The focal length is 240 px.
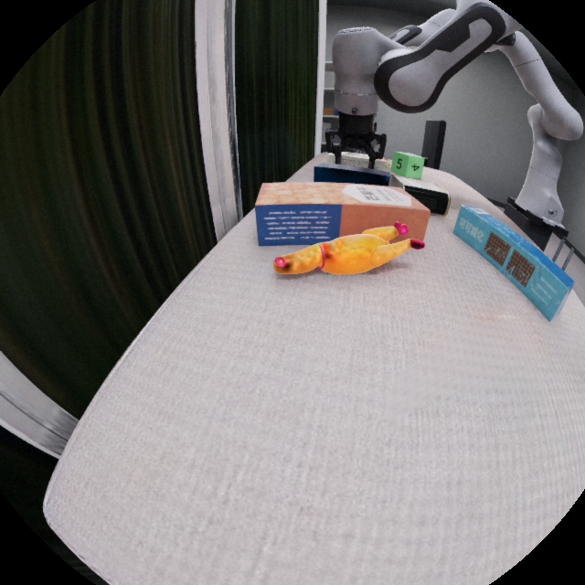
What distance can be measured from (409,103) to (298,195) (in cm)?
23.1

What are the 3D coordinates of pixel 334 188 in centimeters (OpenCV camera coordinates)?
(5.3, -13.2, 28.6)

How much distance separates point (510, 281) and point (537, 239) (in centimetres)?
60.0

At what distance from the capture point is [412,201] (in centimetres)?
26.5

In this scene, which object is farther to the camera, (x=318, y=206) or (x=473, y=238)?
(x=473, y=238)

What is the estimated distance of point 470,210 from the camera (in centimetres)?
26.8

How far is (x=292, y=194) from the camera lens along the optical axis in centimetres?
26.6

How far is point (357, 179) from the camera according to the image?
45.2cm

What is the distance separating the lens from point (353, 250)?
0.21 m

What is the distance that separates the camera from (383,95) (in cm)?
26.2

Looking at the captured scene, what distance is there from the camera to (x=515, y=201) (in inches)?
20.52

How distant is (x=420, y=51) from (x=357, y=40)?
0.12 meters

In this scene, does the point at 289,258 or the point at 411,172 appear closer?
the point at 289,258

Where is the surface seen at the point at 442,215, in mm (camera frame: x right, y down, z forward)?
(265, -136, 356)

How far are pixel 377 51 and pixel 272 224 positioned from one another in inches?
14.50

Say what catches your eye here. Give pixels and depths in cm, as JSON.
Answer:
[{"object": "orange rubber chicken", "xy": [367, 251], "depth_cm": 21.4}, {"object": "green die", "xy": [400, 167], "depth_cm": 59.2}, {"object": "long blue cookie box", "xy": [478, 234], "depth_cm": 26.3}]

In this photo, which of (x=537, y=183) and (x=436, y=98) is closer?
(x=436, y=98)

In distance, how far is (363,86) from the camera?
0.31 m
